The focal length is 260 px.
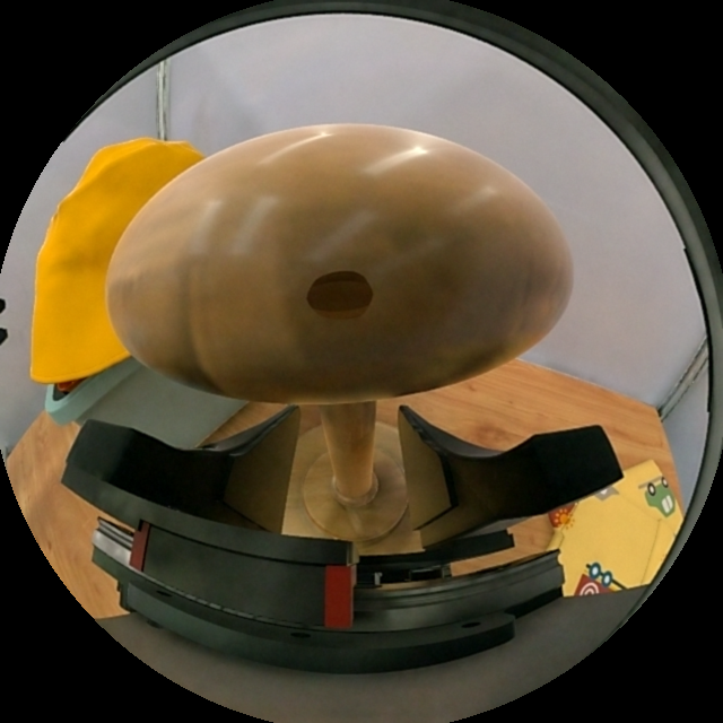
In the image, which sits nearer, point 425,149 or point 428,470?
point 425,149

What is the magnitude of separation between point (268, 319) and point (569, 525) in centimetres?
27.7

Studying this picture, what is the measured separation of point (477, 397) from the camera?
0.286 m

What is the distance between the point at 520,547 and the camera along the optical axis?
0.150 meters

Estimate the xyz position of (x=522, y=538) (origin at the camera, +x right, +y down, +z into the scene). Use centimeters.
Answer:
(14.2, 15.5, 15.6)

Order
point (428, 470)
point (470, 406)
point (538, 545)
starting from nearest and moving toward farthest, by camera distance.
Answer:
1. point (428, 470)
2. point (538, 545)
3. point (470, 406)

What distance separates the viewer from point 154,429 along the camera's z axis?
6.67 inches

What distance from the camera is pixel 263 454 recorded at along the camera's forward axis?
8.8cm

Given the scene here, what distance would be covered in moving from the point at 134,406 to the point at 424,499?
0.702 ft

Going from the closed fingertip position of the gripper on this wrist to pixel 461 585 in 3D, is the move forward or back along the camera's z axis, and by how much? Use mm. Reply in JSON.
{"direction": "back", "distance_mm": 117}

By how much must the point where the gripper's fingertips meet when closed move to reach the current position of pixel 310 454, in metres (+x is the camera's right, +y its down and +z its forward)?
(-0.038, 0.059, 0.074)

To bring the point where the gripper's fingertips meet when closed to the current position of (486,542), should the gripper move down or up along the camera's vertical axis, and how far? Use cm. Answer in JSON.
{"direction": "down", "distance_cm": 3.2}

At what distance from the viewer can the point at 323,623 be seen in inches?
0.66

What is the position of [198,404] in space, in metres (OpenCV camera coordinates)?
(-0.157, 0.042, 0.209)

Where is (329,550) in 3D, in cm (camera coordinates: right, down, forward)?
(-0.4, 2.1, 2.3)

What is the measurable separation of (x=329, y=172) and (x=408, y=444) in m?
0.115

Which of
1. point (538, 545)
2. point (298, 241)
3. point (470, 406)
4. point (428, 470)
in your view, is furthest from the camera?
point (470, 406)

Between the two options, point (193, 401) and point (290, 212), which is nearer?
point (290, 212)

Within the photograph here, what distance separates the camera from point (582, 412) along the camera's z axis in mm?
253

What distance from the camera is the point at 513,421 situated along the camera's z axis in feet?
0.835

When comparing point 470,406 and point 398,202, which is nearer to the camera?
point 398,202

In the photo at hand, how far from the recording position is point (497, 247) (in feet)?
0.062

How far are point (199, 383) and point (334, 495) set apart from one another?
179mm

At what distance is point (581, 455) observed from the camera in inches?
1.11

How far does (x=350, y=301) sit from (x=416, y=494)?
0.271ft

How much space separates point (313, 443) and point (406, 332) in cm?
22.3

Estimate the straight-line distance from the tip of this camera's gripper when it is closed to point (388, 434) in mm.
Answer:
106
